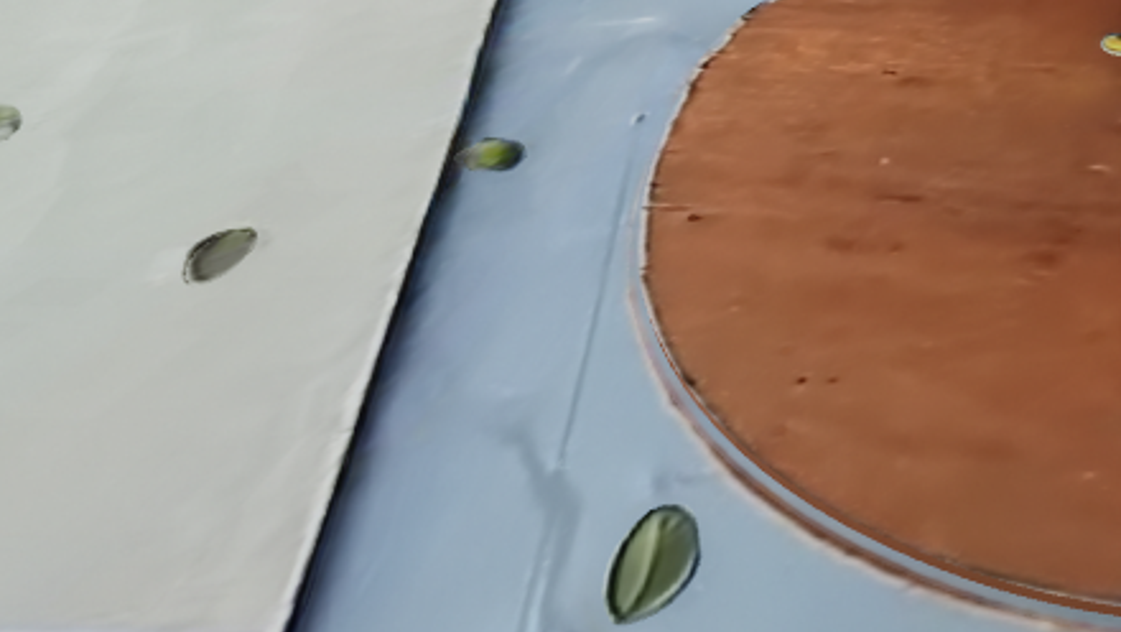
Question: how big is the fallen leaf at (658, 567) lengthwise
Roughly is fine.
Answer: 0.06m

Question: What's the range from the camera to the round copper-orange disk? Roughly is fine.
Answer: 0.73m

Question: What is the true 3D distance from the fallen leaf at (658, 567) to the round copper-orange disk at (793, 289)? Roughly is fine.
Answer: 0.16m

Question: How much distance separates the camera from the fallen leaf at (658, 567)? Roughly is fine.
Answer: 0.66m

